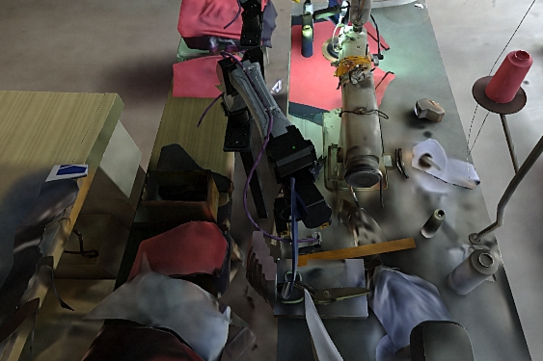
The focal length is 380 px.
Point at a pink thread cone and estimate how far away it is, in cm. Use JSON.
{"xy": [504, 76], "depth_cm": 75.0}
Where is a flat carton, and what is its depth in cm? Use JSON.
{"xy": [314, 276], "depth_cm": 88.6}
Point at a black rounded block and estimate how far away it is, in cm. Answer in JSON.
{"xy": [439, 357], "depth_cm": 59.8}
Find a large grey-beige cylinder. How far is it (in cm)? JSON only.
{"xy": [354, 137], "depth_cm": 89.4}
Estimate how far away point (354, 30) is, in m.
1.084
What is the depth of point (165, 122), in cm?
166.1
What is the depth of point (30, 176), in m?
1.055
